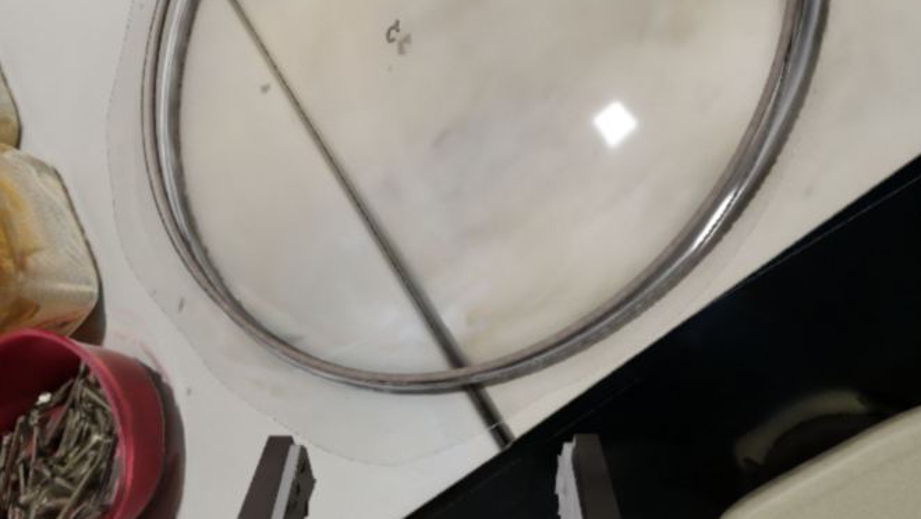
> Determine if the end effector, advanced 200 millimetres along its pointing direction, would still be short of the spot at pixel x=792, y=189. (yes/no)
No.
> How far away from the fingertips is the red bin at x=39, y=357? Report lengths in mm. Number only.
385
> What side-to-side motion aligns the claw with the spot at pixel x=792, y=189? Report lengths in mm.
right 144
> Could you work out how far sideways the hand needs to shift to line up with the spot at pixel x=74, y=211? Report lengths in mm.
left 295
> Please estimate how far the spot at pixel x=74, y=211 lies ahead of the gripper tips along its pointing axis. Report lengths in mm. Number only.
300
